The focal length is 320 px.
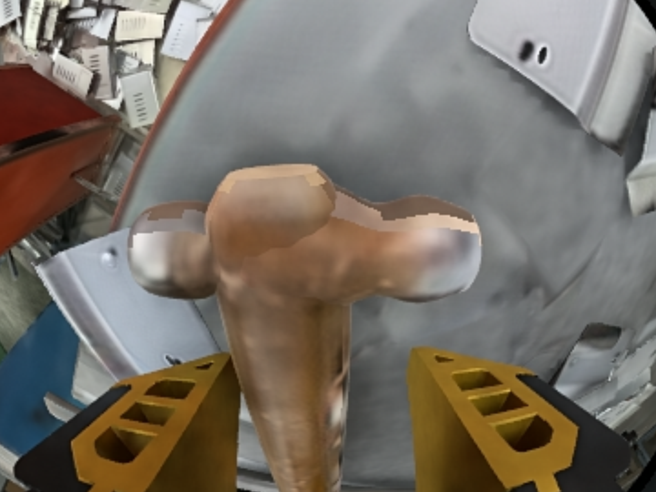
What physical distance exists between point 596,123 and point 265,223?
10.0cm

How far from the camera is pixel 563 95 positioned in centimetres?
6.4

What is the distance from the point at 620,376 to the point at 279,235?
9.20 inches

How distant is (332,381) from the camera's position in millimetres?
78

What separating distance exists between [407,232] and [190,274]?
0.045 m

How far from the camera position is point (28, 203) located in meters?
0.492

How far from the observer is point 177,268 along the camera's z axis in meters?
0.060

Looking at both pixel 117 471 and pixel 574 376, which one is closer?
pixel 117 471

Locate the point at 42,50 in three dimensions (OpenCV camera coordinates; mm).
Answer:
(-834, -595, 558)

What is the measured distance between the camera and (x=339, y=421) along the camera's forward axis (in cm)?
8.9

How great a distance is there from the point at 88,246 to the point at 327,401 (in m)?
0.085

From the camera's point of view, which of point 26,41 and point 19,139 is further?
point 26,41

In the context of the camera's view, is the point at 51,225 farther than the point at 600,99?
Yes

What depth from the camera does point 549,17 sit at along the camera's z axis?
0.055 m

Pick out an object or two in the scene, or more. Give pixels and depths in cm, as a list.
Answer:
- silver component (602, 394): 12.7 cm
- silver clip (582, 367): 12.3 cm

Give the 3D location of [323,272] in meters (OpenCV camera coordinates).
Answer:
(-0.001, 0.005, 0.061)

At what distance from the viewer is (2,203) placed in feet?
1.293

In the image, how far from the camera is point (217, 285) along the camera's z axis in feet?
0.213
